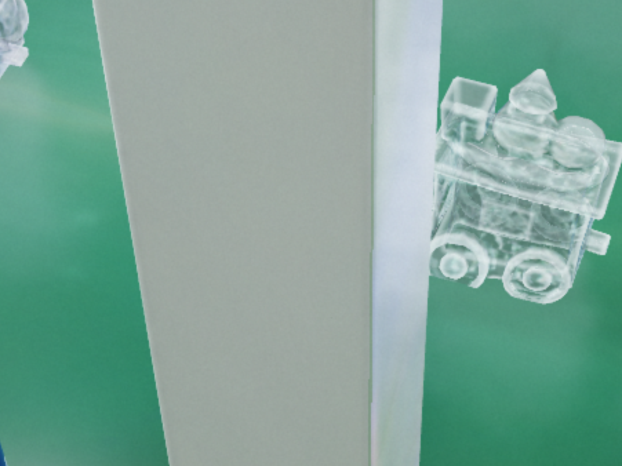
In this image, the depth of the toy train wagon at pixel x=488, y=218 is roughly 45.2 cm.
Relative to the camera, the surface at x=229, y=206 sits at a depth of 21.9 cm.
The depth of the surface at x=240, y=200 is 21.7 cm.
In this image, the depth of the surface at x=186, y=257 is roughly 23.1 cm.
Of the surface at x=146, y=98 and the surface at x=160, y=381, nearest the camera position is the surface at x=146, y=98.
